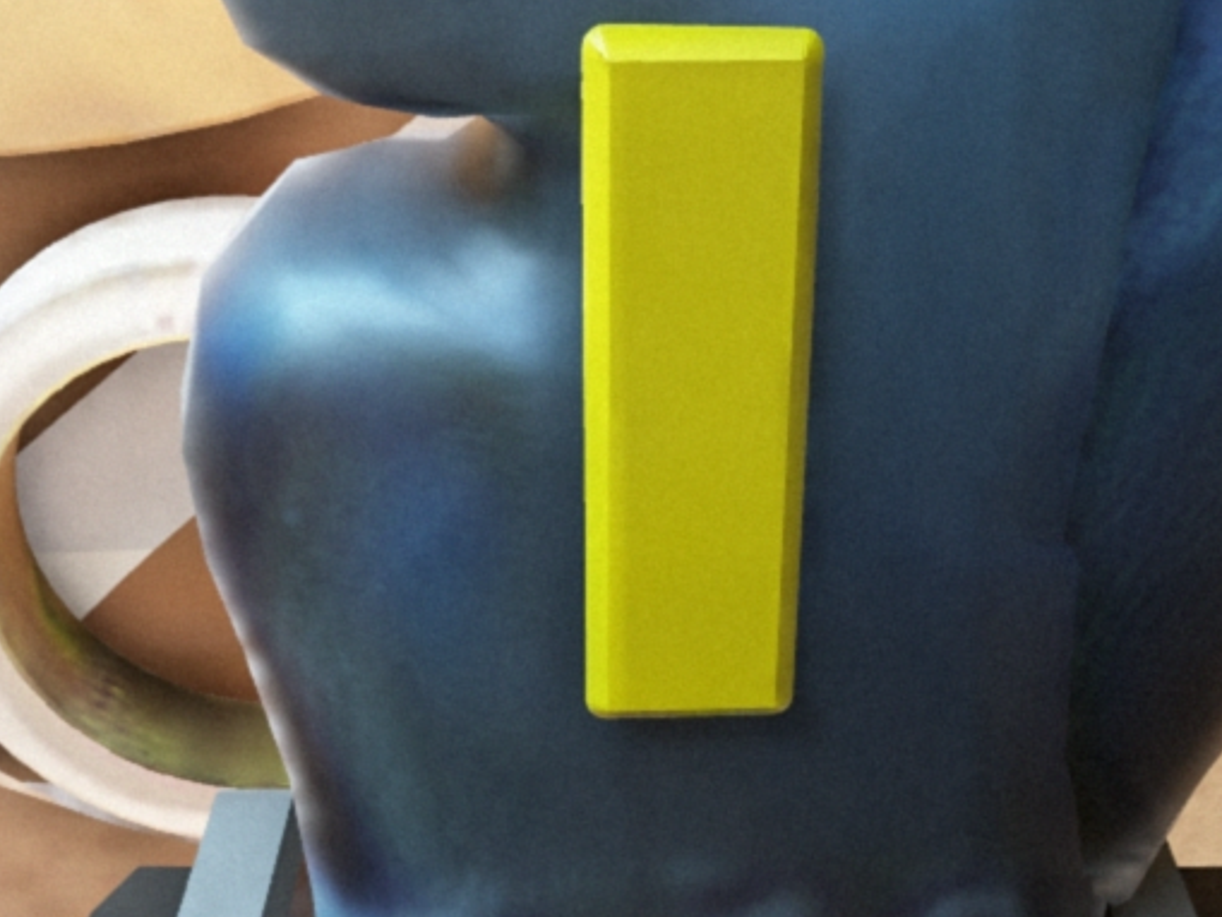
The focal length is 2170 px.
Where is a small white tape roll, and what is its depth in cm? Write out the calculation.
Location: (162, 754)
Opposite edges: (63, 238), (92, 816)
Size in the image = √((92 − 63)² + (816 − 238)²) = 579 px
Actual size ≈ 9.2 cm
Distance = focal length × actual size ÷ size in the image = 2170 × 9.2 ÷ 579 = 34.5 cm
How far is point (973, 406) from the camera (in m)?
0.10
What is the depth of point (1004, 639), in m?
0.11
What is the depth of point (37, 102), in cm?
29.8
